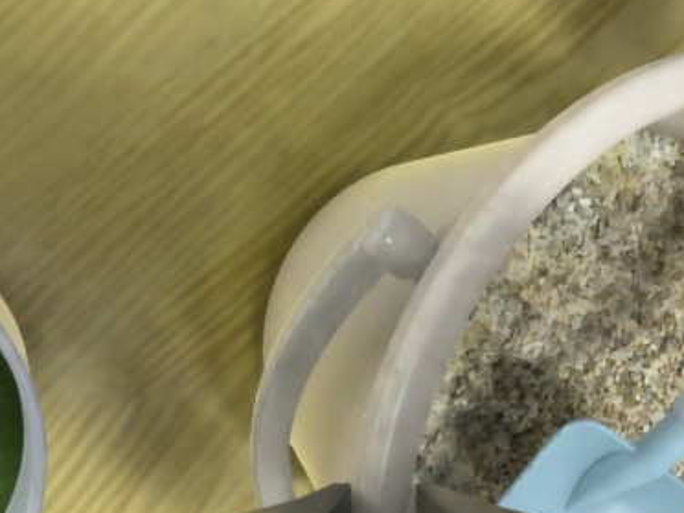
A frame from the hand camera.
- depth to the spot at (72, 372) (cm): 27.3
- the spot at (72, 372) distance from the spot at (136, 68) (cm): 12.7
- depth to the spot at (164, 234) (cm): 28.1
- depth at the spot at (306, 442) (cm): 22.2
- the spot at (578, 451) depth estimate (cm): 19.2
